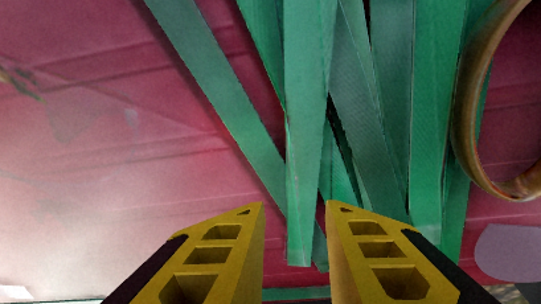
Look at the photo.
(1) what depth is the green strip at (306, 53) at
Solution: 7.1 cm.
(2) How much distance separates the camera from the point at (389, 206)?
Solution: 10.0 cm.
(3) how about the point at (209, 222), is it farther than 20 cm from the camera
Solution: No.
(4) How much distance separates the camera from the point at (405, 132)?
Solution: 8.2 cm.
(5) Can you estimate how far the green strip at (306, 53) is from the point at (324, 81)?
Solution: 1.1 cm.
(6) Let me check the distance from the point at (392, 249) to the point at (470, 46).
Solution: 7.0 cm.
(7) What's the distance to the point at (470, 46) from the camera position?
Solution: 6.2 cm.
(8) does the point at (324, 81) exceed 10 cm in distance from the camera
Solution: No.
